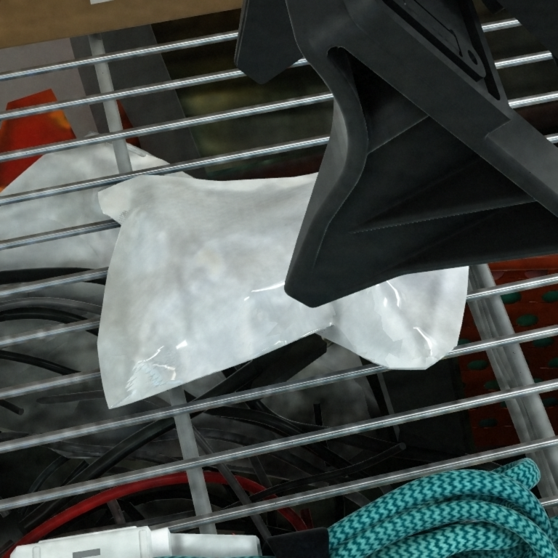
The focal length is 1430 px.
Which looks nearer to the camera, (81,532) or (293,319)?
(293,319)

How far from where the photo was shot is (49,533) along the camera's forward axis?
2.148 feet

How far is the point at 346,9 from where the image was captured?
0.816 feet

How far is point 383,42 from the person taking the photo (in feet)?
0.83

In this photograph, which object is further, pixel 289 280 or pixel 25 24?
pixel 25 24

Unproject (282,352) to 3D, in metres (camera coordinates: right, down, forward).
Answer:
(0.001, 0.030, 0.573)

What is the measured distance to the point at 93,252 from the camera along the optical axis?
584mm

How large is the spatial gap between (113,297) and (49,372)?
140mm

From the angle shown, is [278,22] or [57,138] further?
[57,138]

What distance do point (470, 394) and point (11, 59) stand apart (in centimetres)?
40.1

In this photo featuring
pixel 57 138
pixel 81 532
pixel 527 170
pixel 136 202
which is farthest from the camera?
pixel 57 138

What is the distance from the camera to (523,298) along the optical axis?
705mm

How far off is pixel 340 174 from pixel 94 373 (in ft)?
0.64

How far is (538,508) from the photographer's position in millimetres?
397

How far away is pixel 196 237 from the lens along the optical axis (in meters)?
0.47

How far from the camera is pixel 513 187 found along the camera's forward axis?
307 millimetres

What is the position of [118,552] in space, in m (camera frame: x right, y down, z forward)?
(-0.044, 0.075, 0.389)

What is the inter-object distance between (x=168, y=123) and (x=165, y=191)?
0.160ft

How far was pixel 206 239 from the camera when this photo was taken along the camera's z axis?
0.47 meters

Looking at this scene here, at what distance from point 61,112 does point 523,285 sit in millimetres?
422

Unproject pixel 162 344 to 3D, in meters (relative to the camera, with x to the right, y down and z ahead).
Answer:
(-0.037, 0.021, 0.453)

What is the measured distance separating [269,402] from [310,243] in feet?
0.91

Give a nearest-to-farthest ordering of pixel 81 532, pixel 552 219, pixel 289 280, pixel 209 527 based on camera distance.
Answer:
pixel 552 219 → pixel 289 280 → pixel 209 527 → pixel 81 532
